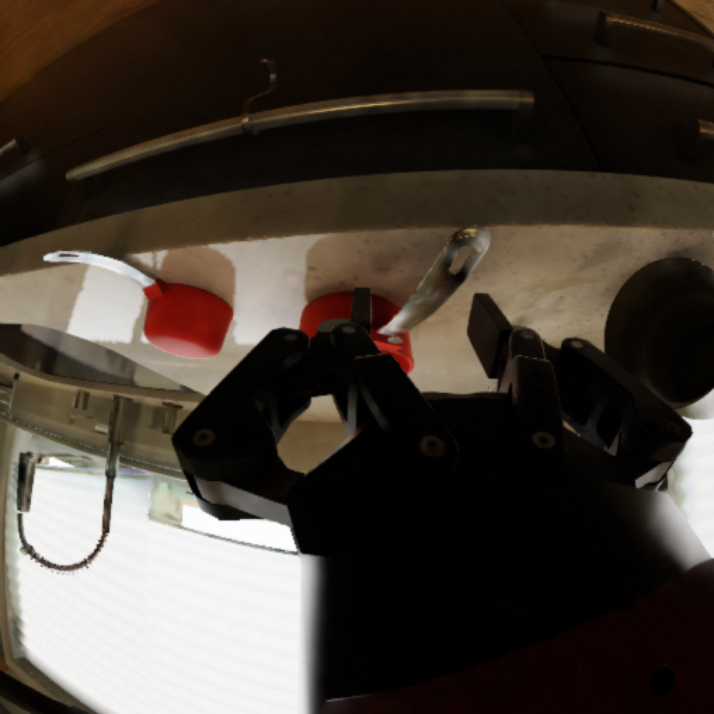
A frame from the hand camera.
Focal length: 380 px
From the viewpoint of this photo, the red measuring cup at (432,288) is 15.3 cm away.
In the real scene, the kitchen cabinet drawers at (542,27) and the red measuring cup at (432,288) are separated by 31.3 cm, point to point.
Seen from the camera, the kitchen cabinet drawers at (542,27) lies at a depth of 22.3 cm.
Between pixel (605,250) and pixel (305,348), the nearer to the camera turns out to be pixel (305,348).
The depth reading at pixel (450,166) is 17.9 cm.
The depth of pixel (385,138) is 19.4 cm.
